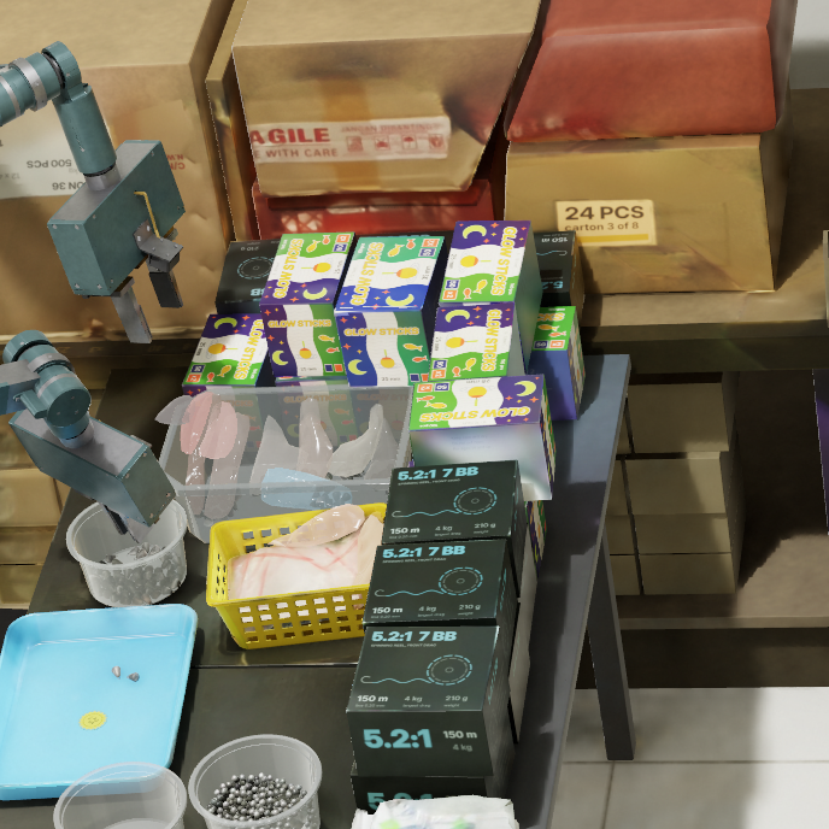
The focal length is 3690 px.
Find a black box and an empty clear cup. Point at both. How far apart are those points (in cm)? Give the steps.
Black box: pixel (459, 716), depth ≈ 320.9 cm
Empty clear cup: pixel (137, 807), depth ≈ 337.6 cm
Gap in the image plane ≈ 30.6 cm
Depth gap = 337.6 − 320.9 = 16.7 cm
Total distance = √(gap in the image plane² + depth gap²) = √(30.6² + 16.7²) = 34.9 cm
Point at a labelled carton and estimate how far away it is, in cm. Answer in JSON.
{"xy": [688, 201], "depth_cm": 384.6}
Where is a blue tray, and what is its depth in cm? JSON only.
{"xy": [46, 750], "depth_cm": 347.9}
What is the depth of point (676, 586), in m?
4.129
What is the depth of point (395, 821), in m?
3.222
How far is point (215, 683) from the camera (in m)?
3.526
